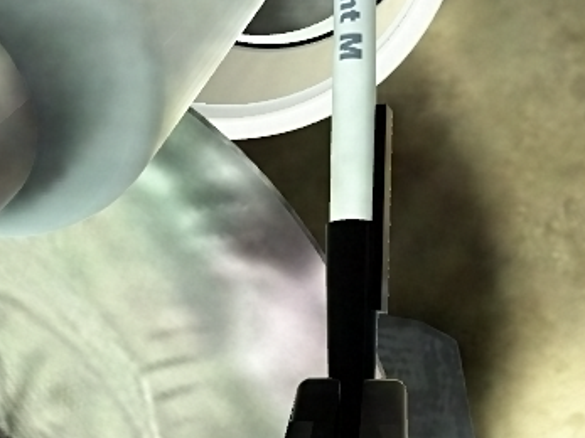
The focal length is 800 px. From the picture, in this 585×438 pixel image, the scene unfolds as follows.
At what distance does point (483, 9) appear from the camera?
0.231 m

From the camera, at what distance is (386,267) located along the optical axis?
0.413 feet

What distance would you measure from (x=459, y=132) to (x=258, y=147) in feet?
0.215

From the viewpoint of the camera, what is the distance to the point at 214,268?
0.191 metres

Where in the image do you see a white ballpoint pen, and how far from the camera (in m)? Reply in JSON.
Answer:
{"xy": [361, 299], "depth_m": 0.122}

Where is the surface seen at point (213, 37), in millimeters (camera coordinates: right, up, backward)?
(-12, 28, -123)

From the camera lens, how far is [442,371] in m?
0.273

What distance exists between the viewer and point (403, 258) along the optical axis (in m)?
0.274

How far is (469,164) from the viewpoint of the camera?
0.254 m

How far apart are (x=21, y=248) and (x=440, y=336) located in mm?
137

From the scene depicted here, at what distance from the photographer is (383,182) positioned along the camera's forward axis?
0.416 feet

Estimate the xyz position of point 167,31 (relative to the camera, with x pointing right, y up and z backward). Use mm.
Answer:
(-16, 24, -104)

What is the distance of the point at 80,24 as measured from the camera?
0.093m

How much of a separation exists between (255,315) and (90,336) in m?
0.046
